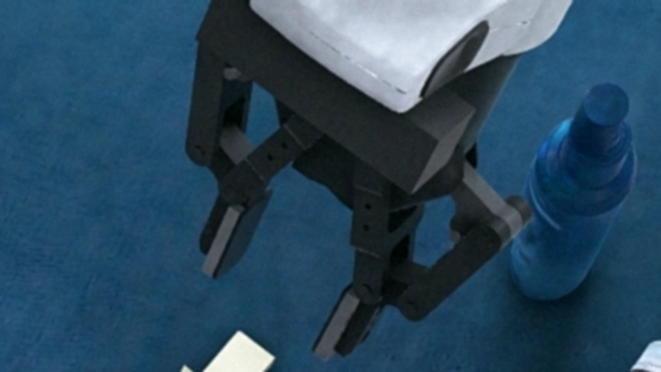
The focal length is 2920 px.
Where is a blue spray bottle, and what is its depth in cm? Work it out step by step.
Pixel: (593, 193)
Edges: (525, 181), (611, 224)
Span in the image = √((611 − 525)² + (224 − 181)²) = 96 px
Physical span ≈ 3.8 cm
Distance = focal length × physical span / span in the image = 2920 × 3.8 / 96 = 115.6 cm
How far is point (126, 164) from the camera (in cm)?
122.5
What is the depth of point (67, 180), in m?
1.222
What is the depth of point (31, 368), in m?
1.193
